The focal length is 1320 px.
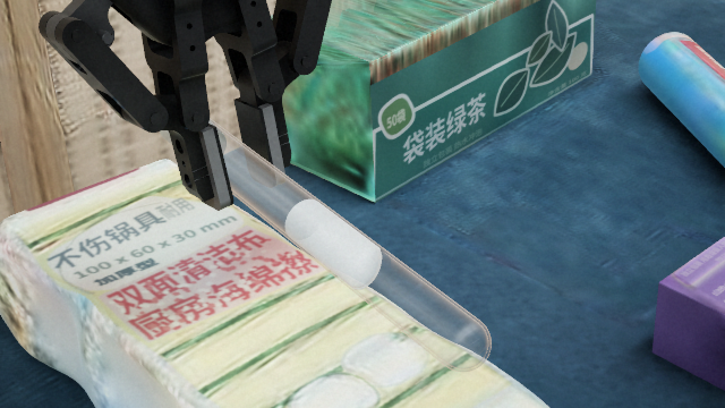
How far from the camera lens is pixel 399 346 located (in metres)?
0.568

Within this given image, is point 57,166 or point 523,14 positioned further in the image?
point 57,166

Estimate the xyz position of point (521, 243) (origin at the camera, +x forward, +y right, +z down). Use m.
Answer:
(0.773, 0.093, 0.023)

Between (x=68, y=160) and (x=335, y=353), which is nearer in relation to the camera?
(x=335, y=353)

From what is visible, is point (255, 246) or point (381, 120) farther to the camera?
point (381, 120)

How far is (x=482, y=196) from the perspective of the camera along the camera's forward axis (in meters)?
0.821

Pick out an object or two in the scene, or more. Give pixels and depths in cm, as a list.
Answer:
- clear test tube (283,209): 52.9 cm

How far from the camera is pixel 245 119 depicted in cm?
57.0

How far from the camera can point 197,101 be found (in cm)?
53.7

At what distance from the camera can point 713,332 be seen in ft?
2.096

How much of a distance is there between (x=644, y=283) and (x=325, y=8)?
0.274m

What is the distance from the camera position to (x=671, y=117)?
0.909 m

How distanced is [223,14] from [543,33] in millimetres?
411

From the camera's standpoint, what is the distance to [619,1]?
1097mm

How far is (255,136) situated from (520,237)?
0.843 ft

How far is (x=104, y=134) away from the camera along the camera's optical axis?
4.104ft

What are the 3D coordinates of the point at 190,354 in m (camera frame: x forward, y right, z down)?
(0.567, -0.074, 0.064)

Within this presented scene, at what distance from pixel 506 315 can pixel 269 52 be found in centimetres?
23.3
